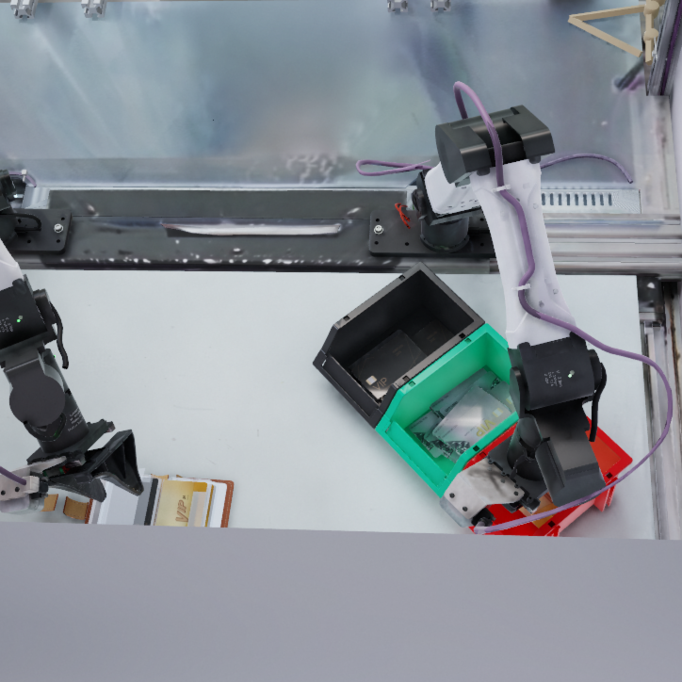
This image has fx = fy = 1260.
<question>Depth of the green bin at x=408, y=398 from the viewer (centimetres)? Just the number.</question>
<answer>149</answer>
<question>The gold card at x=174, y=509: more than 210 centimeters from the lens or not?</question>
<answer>no</answer>
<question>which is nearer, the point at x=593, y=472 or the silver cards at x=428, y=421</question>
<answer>point at x=593, y=472</answer>
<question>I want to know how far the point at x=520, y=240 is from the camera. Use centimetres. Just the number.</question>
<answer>123</answer>
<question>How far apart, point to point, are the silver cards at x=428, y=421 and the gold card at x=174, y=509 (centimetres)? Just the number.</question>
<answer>32</answer>
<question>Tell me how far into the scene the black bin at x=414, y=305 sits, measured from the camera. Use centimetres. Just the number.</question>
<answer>162</answer>
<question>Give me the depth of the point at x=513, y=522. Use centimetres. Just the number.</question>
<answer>126</answer>
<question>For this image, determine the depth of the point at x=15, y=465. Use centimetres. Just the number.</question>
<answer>156</answer>
